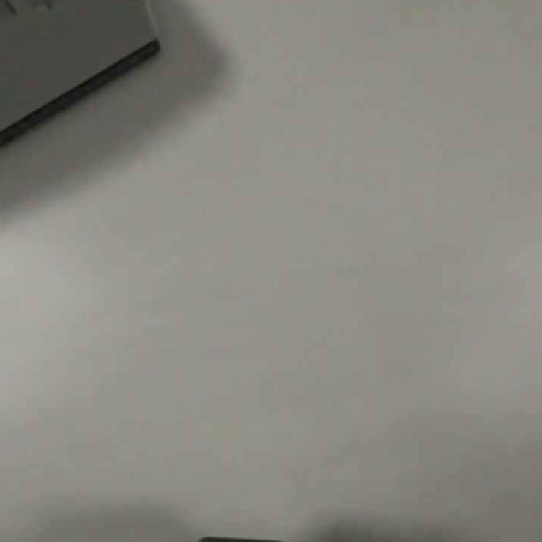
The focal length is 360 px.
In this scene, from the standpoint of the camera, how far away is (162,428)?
0.118m

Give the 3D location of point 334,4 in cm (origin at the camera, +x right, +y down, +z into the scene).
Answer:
(2.5, -10.4, 17.5)

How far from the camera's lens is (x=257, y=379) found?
125mm

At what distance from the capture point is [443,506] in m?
0.112

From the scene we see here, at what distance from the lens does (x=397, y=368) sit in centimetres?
12.7

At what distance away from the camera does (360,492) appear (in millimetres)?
113

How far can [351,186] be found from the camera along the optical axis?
0.491 feet

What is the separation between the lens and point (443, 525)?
4.35 inches

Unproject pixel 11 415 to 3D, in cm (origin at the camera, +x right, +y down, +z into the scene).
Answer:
(-9.5, 5.4, 11.9)

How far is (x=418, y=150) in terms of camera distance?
0.155m

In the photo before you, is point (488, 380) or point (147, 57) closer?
point (488, 380)

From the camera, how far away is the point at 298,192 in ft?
0.487

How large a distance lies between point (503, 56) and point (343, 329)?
128mm

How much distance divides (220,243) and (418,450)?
10.4cm

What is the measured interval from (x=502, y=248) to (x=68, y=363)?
6.59 inches

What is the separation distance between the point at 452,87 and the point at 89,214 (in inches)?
5.94

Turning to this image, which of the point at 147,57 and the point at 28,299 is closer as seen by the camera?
the point at 28,299

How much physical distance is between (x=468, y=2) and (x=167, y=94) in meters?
0.128

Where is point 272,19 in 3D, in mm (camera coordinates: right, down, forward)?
(-1, -98, 173)

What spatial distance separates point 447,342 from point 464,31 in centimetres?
12.6
